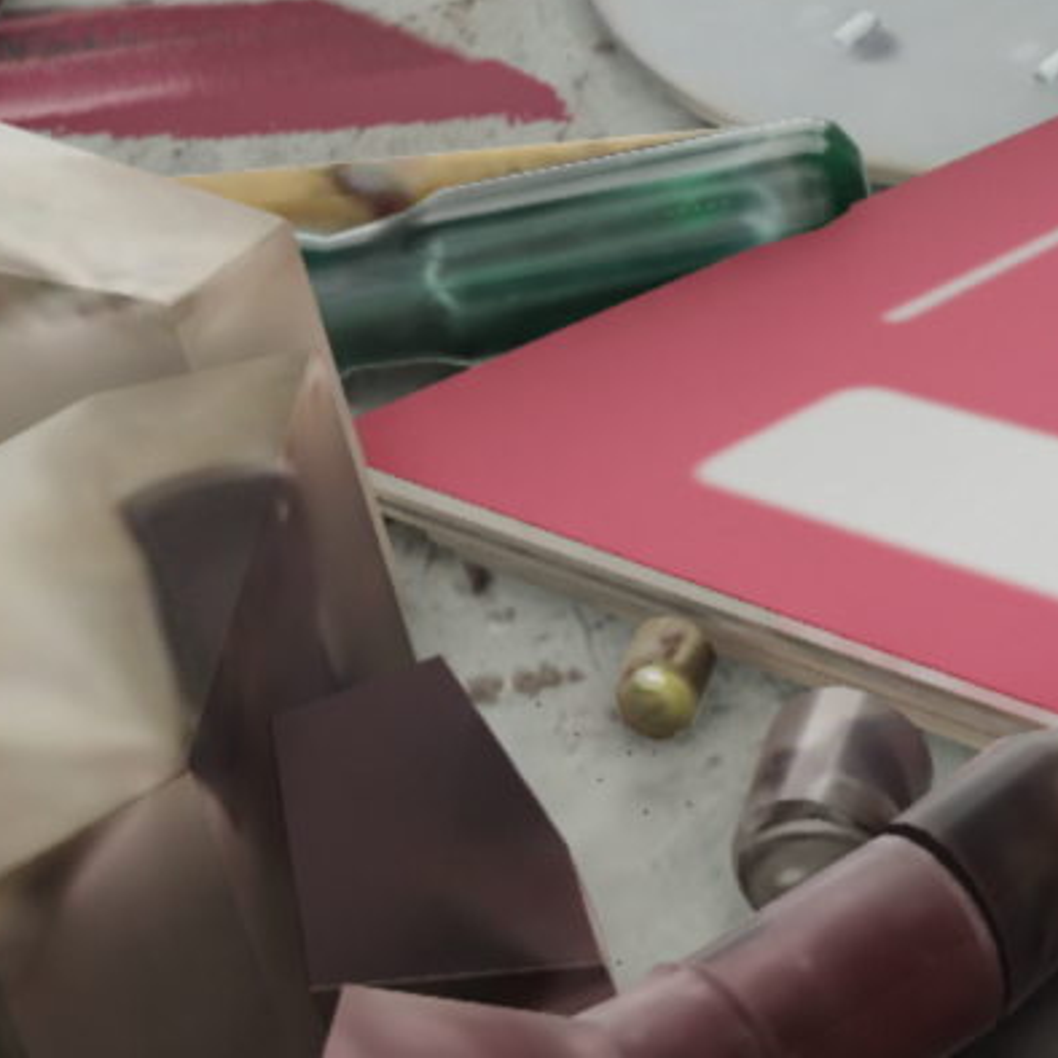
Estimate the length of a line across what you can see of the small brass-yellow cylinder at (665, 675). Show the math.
Real size ≈ 1.7 cm
Edges: (642, 735), (688, 620)
Apparent size = √((688 - 642)² + (735 - 620)²) = 124 px
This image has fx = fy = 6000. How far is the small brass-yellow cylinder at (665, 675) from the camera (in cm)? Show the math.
Depth = focal length × real size / apparent size = 6000 × 1.7 / 124 = 82.3 cm
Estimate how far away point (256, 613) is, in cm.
75.7
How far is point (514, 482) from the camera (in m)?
0.834
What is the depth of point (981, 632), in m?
0.783
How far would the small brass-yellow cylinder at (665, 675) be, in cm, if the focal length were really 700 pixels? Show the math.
Depth = focal length × real size / apparent size = 700 × 1.7 / 124 = 9.6 cm
